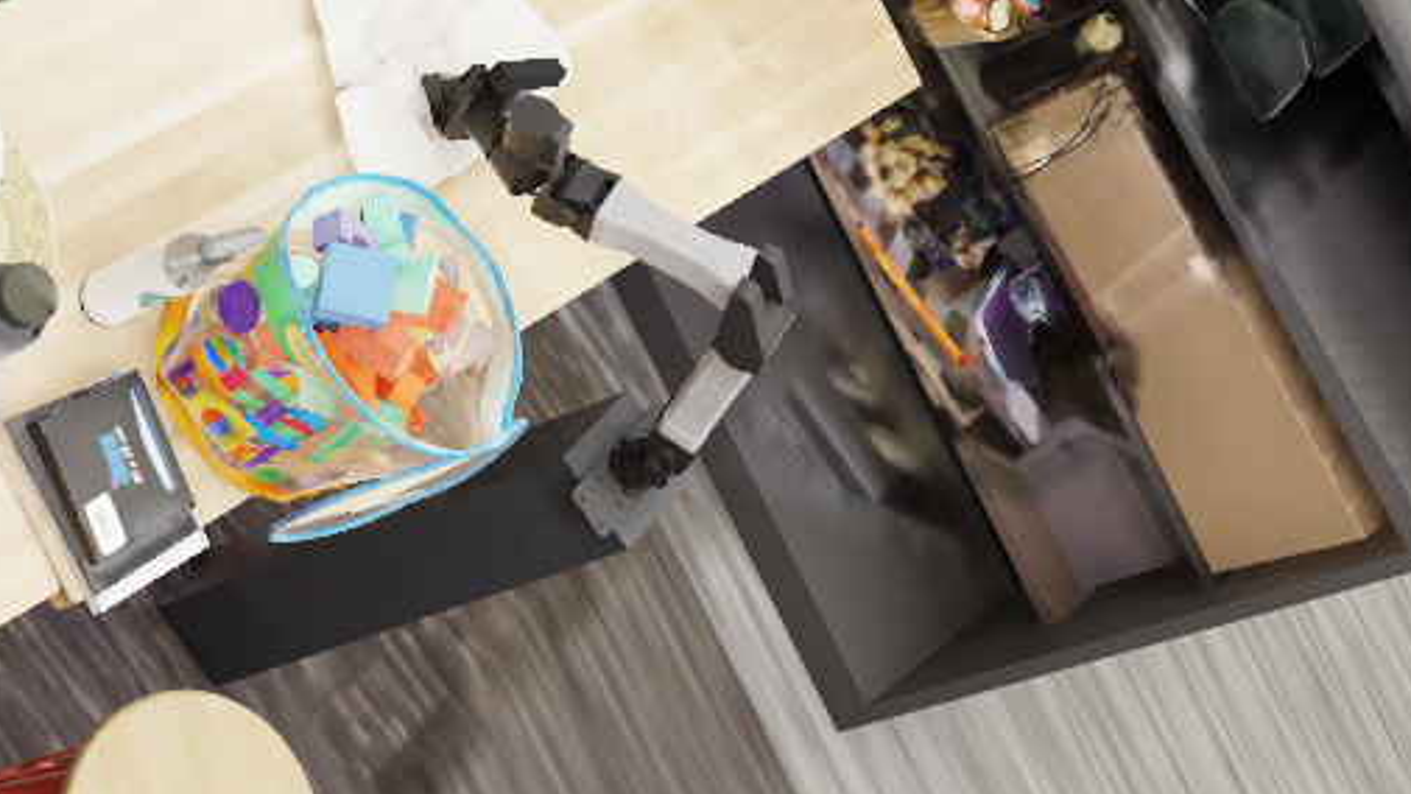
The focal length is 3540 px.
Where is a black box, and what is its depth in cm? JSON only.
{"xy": [115, 420], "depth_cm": 365.9}
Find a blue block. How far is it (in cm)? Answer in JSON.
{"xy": [342, 292], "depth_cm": 364.2}
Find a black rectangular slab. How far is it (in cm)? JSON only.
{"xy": [185, 521], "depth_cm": 371.0}
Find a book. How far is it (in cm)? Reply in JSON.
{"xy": [115, 591], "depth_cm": 363.2}
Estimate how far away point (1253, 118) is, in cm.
493.3
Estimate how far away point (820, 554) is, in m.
5.608
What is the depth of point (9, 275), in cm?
337.3
